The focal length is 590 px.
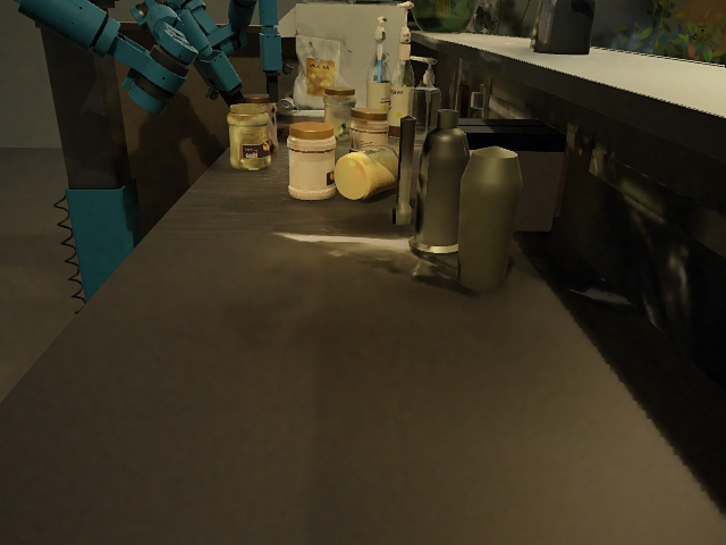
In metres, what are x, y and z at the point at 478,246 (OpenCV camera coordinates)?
(0.160, -0.035, 0.820)

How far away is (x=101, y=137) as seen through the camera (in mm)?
1439

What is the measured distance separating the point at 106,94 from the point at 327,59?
0.785 meters

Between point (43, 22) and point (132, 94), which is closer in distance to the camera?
point (43, 22)

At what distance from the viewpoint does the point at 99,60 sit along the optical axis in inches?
54.13

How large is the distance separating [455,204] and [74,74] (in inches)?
39.06

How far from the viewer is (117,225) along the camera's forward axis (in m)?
1.520

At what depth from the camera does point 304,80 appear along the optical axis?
6.417 ft

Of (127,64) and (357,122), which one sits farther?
(357,122)

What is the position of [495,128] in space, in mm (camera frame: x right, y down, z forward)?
(234, -254, 1046)

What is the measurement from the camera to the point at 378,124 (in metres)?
1.347

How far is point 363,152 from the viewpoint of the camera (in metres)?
1.216

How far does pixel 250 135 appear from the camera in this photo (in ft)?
4.639

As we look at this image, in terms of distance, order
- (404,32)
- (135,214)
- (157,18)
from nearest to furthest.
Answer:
(157,18), (135,214), (404,32)

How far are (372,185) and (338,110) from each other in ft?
2.135

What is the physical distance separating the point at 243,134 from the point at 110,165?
351 mm

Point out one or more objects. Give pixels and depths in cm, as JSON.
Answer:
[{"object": "lidded jar", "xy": [311, 182], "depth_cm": 121.4}, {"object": "thin dark rod", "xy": [404, 207], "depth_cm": 109.5}, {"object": "milk tea bag", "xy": [314, 59], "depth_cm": 195.1}, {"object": "yellowish jar", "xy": [373, 162], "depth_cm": 120.2}, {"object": "yellow-green jar", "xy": [246, 150], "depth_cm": 142.7}, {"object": "shaker", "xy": [478, 261], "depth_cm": 83.0}]

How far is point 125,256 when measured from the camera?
61.21 inches
